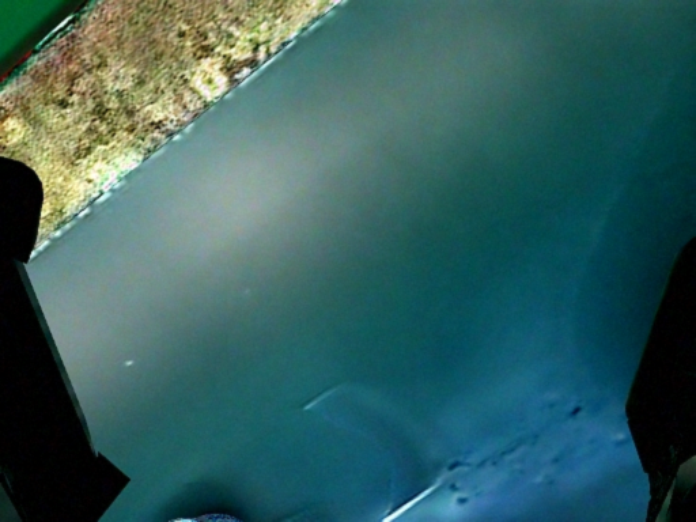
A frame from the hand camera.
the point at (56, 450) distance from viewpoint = 11.5 cm
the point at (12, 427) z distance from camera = 10.0 cm
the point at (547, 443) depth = 30.2 cm
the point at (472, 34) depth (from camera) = 25.1 cm
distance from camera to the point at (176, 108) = 26.4 cm
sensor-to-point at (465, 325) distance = 28.7 cm
